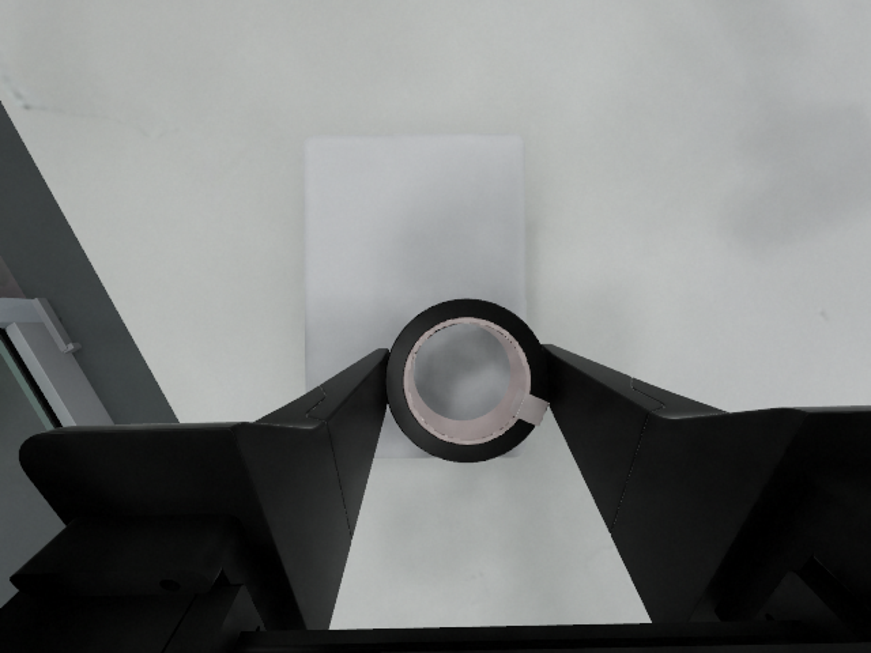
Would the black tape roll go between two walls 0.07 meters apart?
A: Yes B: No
A
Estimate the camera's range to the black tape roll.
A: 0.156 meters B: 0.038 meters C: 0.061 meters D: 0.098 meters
D
